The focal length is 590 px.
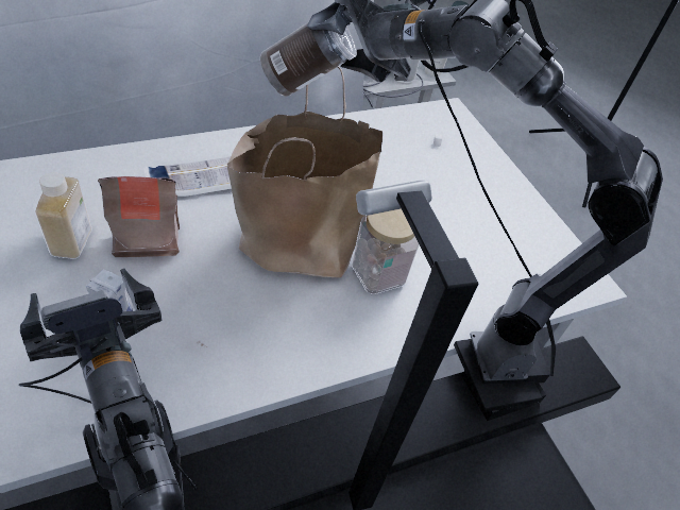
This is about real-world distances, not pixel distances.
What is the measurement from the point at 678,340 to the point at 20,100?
2.217 meters

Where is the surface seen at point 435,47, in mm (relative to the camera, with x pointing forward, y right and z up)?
(700, 112, 245)

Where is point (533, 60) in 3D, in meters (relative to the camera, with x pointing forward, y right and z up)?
(0.660, 0.216, 0.217)

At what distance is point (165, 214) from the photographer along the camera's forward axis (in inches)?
40.92

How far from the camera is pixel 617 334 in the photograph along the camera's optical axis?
6.878ft

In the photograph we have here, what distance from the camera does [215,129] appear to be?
178.9 cm

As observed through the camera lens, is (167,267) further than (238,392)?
Yes

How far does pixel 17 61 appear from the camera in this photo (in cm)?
143.3

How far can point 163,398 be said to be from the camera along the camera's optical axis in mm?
929

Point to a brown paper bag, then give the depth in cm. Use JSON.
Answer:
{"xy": [324, 158], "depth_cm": 112.8}

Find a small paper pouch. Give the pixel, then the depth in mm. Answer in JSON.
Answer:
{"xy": [142, 230], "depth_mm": 1048}

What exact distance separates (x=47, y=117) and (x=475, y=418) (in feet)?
4.285

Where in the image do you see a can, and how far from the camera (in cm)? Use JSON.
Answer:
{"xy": [282, 62], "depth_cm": 82.1}

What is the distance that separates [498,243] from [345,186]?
0.435m

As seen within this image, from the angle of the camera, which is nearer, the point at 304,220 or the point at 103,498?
the point at 103,498

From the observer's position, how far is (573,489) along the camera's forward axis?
97.7 centimetres

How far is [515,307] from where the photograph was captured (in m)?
0.903

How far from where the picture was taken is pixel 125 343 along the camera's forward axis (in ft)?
2.313

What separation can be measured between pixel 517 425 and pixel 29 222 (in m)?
0.974

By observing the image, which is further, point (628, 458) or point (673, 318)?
point (673, 318)
